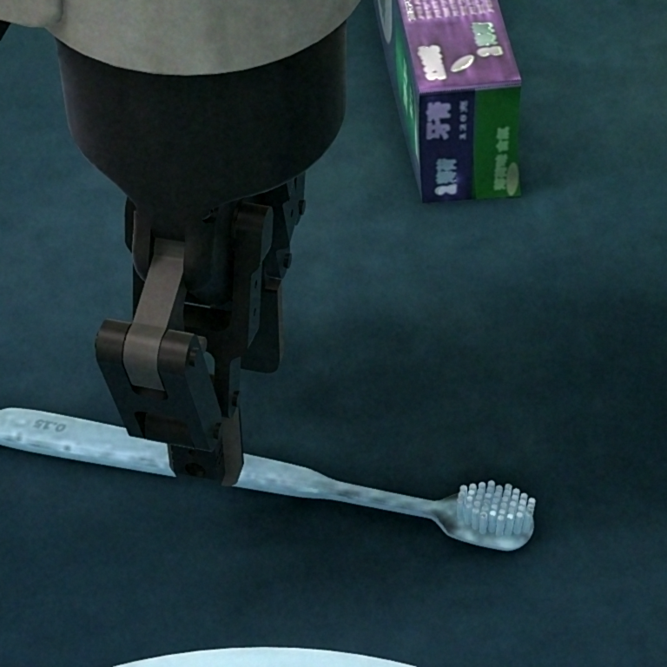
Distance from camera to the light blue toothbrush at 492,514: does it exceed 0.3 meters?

Yes

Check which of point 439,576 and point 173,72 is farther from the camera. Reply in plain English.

As for point 439,576 and point 173,72, the farther away is point 439,576.

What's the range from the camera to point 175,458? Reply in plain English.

Point 175,458 sits 0.559 meters from the camera.

